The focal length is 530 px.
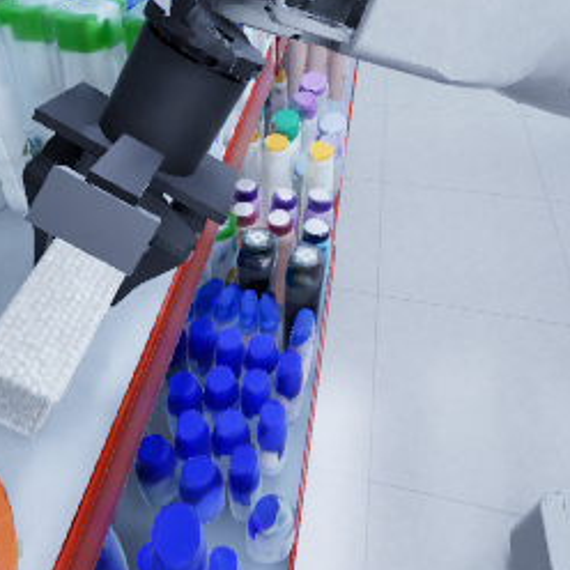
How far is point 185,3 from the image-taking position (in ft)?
0.629

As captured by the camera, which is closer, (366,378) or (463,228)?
(366,378)

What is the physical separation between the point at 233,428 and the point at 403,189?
1773mm

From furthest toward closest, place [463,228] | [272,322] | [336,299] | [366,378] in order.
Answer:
[463,228]
[336,299]
[366,378]
[272,322]

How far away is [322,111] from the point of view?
0.917m

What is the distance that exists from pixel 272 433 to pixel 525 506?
1080 mm

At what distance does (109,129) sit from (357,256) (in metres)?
1.705

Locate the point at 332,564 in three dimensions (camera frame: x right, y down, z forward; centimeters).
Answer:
(8.9, 61.2, 128.7)

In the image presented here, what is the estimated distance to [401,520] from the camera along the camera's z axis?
4.466 feet

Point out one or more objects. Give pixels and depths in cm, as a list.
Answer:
- cotton swab box (56,320): 26.5 cm

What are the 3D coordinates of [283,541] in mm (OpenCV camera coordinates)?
(-7, 233, 526)

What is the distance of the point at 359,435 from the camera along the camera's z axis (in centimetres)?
148.8

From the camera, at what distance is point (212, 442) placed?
56.5 cm

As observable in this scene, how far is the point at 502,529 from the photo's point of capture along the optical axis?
1370 millimetres

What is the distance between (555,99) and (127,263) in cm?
28.9

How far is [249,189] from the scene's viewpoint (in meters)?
0.730

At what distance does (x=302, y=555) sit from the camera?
1293 millimetres

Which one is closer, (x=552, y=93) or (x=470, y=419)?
(x=552, y=93)
